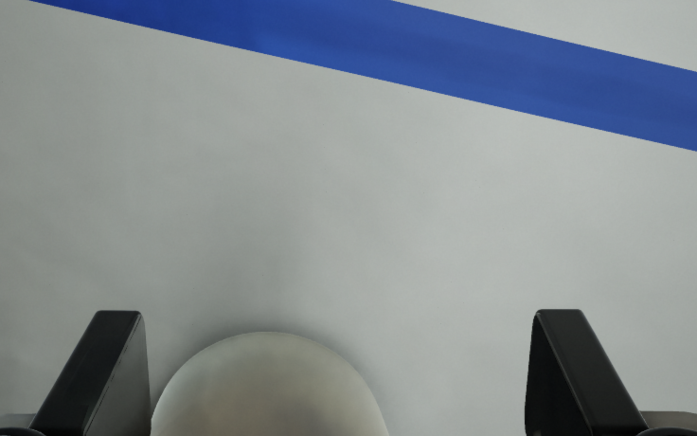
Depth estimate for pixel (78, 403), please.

0.12 metres

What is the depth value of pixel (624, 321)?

0.32 metres

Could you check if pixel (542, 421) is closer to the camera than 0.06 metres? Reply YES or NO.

NO

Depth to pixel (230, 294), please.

0.31 metres

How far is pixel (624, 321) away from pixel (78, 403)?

0.24 metres

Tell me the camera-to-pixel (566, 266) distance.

0.32 metres

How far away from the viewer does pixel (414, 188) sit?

0.31 metres

